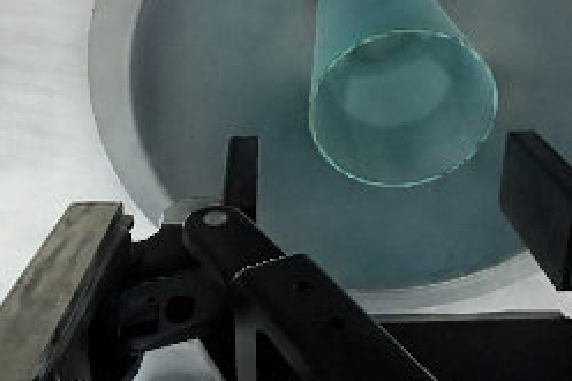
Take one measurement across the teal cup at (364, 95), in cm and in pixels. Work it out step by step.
Real size ≈ 4.7 cm
Edge pixels: (314, 136), (454, 24)
Size in the image = √((454 - 314)² + (136 - 24)²) = 179 px
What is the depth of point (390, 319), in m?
0.101
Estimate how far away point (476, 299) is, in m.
0.227
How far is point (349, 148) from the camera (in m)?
0.197
